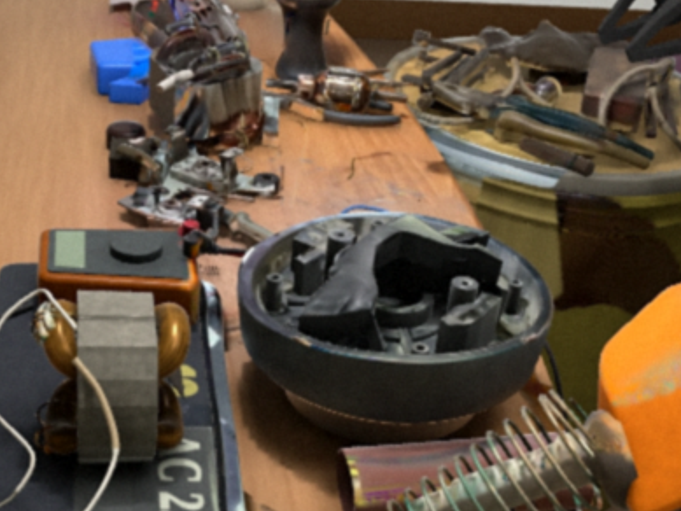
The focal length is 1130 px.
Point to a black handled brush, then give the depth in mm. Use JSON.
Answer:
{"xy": [303, 9], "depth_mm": 904}

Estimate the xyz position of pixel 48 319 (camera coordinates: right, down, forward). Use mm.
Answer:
(-113, 25, 434)

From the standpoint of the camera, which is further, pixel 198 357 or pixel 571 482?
pixel 198 357

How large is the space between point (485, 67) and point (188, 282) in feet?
2.720

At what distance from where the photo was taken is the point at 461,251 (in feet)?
1.725

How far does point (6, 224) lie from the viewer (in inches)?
27.08

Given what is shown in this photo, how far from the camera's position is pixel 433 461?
1.576 feet

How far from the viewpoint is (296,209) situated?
29.32 inches

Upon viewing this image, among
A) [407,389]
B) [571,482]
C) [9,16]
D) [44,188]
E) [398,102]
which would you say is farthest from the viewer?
[9,16]

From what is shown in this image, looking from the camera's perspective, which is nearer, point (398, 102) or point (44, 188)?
point (44, 188)

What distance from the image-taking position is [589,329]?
1126mm

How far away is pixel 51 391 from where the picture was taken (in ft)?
1.620

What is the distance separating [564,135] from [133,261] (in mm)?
618

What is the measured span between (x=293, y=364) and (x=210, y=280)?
168mm

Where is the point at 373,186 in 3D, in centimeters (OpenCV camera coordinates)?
(2.3, -4.8, 78.7)

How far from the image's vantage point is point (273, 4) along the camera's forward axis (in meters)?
1.139

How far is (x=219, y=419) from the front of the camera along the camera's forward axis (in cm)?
50.3

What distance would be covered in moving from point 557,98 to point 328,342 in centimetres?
76.9
